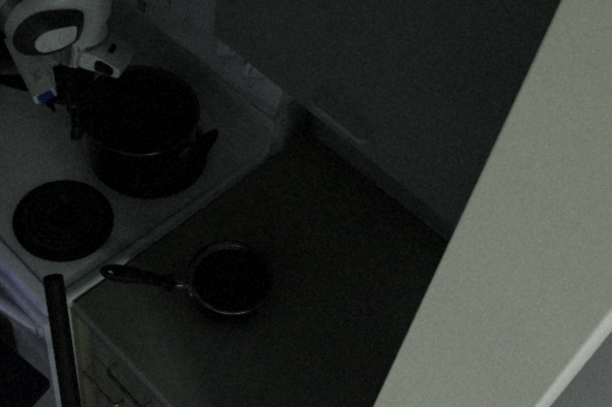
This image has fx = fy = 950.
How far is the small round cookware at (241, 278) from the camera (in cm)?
168.5
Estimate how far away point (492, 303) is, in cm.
71.3
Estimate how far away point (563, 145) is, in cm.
57.8
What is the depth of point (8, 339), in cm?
196.8
